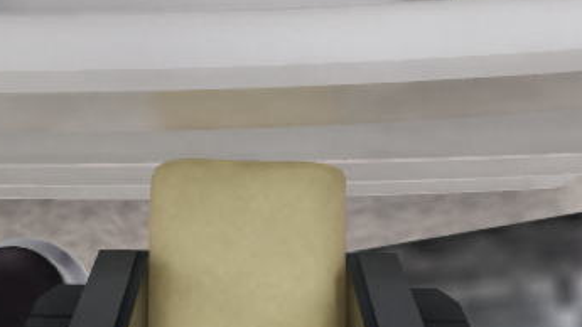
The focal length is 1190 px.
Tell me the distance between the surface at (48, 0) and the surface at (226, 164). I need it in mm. ~31 mm
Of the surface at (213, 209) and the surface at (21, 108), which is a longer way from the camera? the surface at (213, 209)
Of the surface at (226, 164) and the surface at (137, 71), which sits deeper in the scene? the surface at (226, 164)
